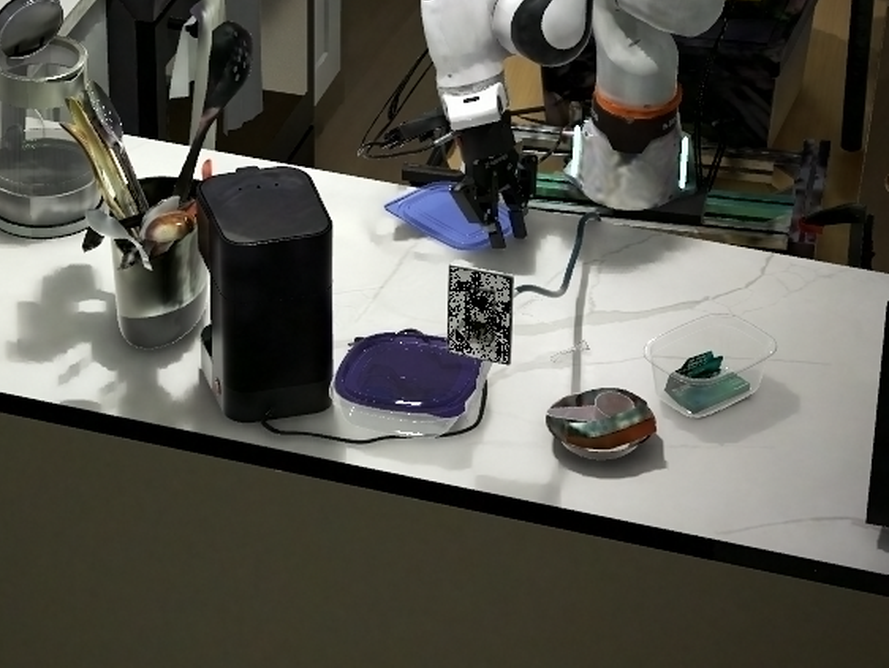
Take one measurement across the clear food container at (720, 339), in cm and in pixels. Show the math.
Actual span ≈ 15.5 cm
Edges: (655, 389), (766, 333)
Apparent span = sqrt((766 - 655)^2 + (389 - 333)^2) = 124 px
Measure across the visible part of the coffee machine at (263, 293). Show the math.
Actual span ≈ 14.8 cm
Edges: (210, 295), (331, 291)
Apparent span = sqrt((331 - 210)^2 + (295 - 291)^2) = 121 px
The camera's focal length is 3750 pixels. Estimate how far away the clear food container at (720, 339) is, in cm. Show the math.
Distance from the camera = focal length * actual span / apparent span = 3750 * 15.5 / 124 = 468.8 cm
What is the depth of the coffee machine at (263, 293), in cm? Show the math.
Distance from the camera = focal length * actual span / apparent span = 3750 * 14.8 / 121 = 458.7 cm
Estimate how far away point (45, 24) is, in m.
4.83
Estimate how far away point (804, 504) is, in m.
4.38
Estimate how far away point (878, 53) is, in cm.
564.4
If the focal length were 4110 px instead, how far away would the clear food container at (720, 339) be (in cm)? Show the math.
Distance from the camera = focal length * actual span / apparent span = 4110 * 15.5 / 124 = 513.8 cm
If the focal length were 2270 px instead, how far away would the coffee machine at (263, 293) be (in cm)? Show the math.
Distance from the camera = focal length * actual span / apparent span = 2270 * 14.8 / 121 = 277.7 cm
